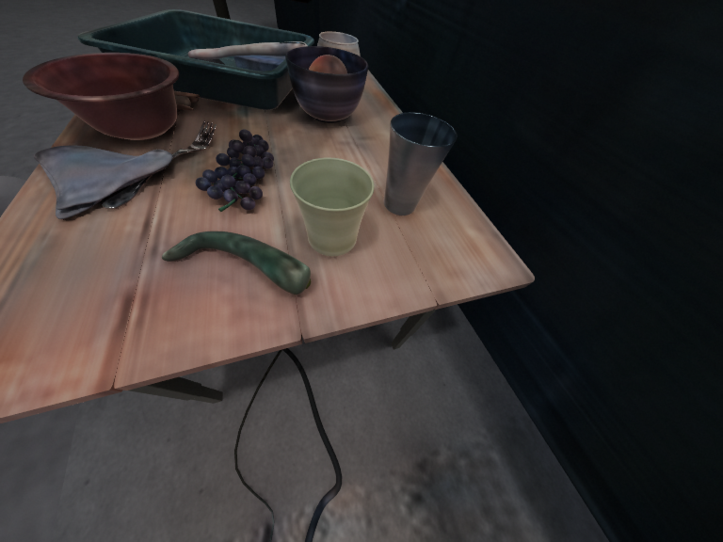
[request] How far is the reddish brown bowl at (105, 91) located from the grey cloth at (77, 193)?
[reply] ~21.7 cm
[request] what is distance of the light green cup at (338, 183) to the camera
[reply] Looks like 26.1 cm.
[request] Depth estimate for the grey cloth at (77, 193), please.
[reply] That's 26.7 cm.
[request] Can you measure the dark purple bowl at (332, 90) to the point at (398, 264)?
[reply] It comes to 32.1 cm.
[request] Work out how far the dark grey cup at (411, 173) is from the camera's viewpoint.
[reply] It's about 26.3 cm away.
